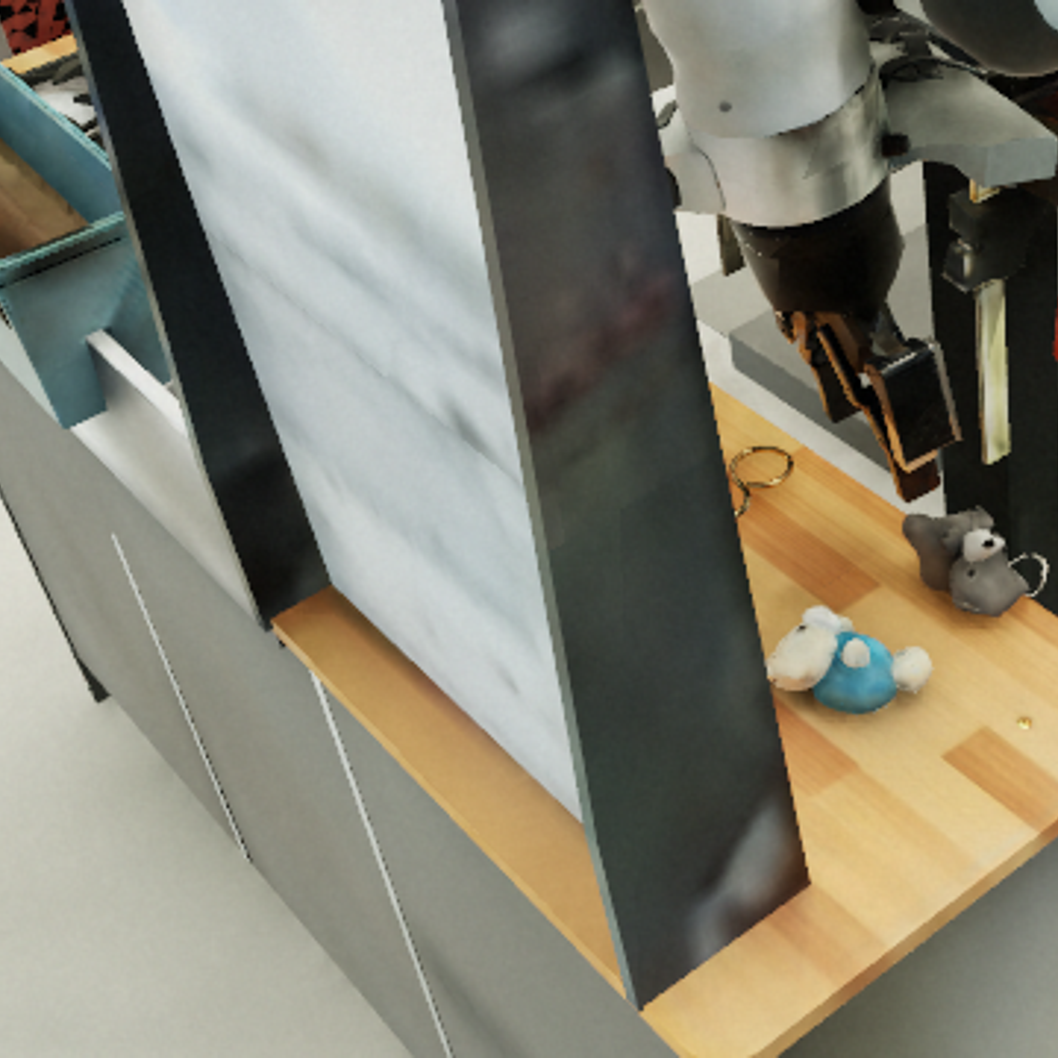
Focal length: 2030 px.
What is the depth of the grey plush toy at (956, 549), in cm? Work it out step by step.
Real span ≈ 6.7 cm
Edges: (915, 514), (1016, 600)
Span in the image = √((1016 - 915)² + (600 - 514)²) = 133 px
Depth = focal length × real span / span in the image = 2030 × 6.7 / 133 = 102.3 cm
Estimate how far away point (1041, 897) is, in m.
1.056
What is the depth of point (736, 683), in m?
0.806
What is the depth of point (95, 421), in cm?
120.1
